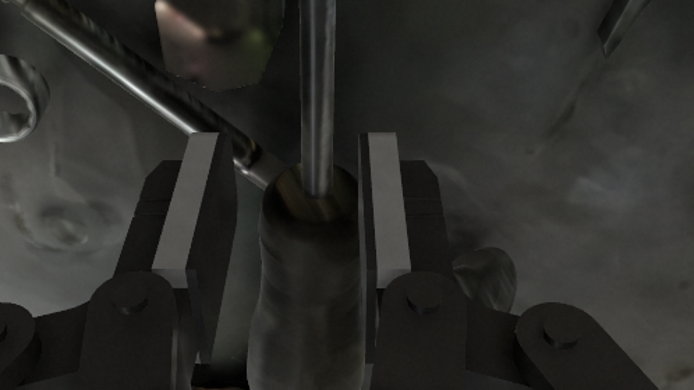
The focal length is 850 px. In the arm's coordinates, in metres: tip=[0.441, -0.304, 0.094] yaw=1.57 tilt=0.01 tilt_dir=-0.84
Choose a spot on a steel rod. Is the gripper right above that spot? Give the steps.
Steel rod: pixel (179, 113)
Where the gripper would land: (307, 53)
Error right in the image: about -0.029 m
Error up in the image: about -0.007 m
Image right, in the arm's axes = (cos(yaw), sin(yaw)) = (cos(1.57), sin(1.57)) = (0.001, 1.000)
Image up, in the arm's axes = (-sin(yaw), cos(yaw)) = (-1.000, 0.001)
Move = error right * image right + error up * image up = -0.029 * (0.001, 1.000) + (-0.007) * (-1.000, 0.001) = (0.007, -0.029) m
Goal = tip + move = (0.441, -0.304) + (0.007, -0.029) = (0.448, -0.333) m
Distance to move = sqrt(0.007^2 + (-0.029)^2) = 0.030 m
Lined up (within 0.02 m)? 0.030 >= 0.02, so no
